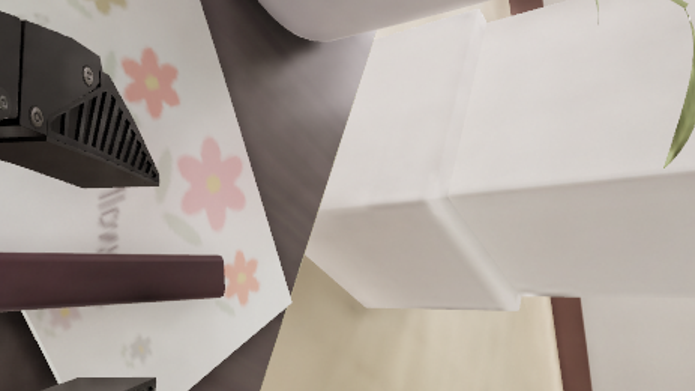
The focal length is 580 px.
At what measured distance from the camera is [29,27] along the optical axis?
131 millimetres

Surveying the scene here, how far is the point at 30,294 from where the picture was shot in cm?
20.4

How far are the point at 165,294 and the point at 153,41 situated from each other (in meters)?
0.118

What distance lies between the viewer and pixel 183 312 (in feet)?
0.900

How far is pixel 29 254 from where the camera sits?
207 mm

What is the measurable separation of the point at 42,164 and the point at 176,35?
0.468 feet

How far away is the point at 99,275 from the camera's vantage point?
0.226 m

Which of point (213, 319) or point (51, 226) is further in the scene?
point (213, 319)

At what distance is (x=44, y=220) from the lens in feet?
0.739

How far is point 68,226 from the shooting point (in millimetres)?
233

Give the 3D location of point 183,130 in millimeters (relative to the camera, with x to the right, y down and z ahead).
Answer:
(-80, -32, 286)

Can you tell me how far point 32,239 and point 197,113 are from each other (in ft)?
0.339

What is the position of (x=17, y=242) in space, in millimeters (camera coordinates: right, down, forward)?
(-123, 18, 216)

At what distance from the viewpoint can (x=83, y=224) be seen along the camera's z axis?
238 mm

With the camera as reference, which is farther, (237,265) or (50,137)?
(237,265)

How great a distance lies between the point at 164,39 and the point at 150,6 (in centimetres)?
1.6

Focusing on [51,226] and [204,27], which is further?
[204,27]

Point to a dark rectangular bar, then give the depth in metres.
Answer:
[198,275], 0.264 metres
